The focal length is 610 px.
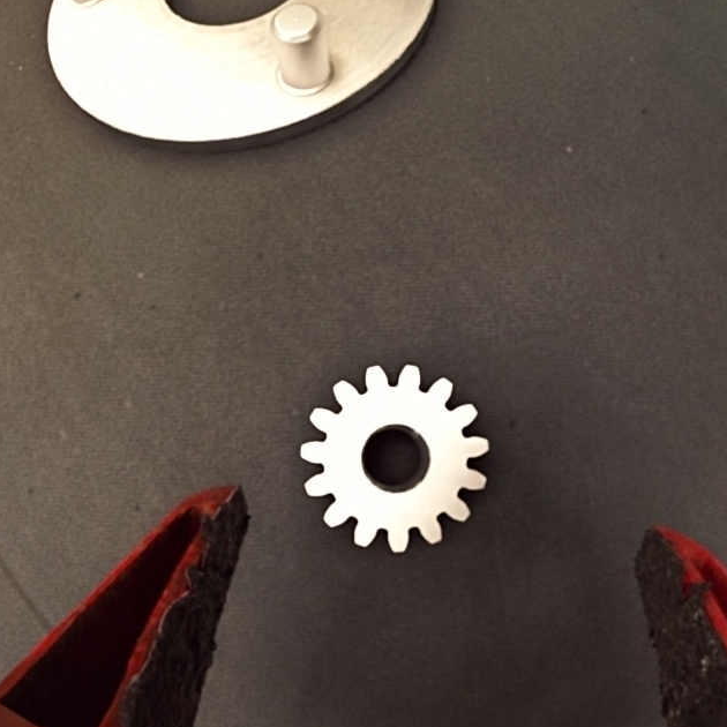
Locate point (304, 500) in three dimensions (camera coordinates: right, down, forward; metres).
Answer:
(-0.016, 0.036, 0.157)

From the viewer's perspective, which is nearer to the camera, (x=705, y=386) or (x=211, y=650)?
(x=211, y=650)

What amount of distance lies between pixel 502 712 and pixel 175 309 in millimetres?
145

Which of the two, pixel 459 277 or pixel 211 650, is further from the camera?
pixel 459 277

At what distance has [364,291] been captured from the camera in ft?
0.540

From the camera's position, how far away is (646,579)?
8.9 centimetres

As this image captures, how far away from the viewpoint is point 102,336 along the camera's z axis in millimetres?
164

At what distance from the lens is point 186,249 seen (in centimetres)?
16.7

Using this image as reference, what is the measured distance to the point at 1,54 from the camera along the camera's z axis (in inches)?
7.10

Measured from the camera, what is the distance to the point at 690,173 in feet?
0.555

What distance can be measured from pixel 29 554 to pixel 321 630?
8.8 centimetres

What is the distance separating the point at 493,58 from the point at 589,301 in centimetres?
8.5

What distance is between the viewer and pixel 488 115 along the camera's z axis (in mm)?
172

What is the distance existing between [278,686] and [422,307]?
112mm

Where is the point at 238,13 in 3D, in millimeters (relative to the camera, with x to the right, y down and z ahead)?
(-44, -118, 180)

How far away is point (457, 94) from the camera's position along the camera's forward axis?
174mm

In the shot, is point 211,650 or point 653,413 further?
point 653,413
